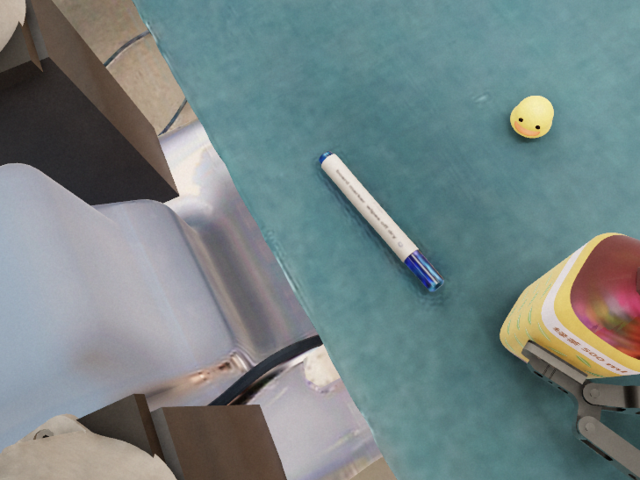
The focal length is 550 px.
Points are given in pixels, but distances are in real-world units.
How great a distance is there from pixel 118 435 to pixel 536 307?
0.31m

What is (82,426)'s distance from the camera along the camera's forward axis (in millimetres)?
421

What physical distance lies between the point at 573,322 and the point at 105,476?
299 mm

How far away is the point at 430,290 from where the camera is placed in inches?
17.06

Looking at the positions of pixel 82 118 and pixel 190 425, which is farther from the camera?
pixel 82 118

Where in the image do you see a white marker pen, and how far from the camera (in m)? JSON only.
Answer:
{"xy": [348, 180], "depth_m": 0.459}

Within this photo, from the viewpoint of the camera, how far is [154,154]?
33.59 inches

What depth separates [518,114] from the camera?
45.4 centimetres

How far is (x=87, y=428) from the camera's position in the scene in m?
0.42

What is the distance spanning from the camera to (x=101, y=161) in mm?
741

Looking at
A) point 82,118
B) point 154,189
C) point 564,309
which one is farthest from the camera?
point 154,189

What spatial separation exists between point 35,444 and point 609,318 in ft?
1.15

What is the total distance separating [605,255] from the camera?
0.889 feet

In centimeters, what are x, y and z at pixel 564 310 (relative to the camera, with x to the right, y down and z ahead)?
(12.6, 3.6, 28.1)

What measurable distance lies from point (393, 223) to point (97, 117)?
0.41m

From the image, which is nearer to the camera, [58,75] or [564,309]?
[564,309]

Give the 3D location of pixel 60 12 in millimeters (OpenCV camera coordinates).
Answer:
(-314, -275, 665)

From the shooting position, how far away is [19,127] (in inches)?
24.42

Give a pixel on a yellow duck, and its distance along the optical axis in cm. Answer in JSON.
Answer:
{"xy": [535, 125], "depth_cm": 44.8}
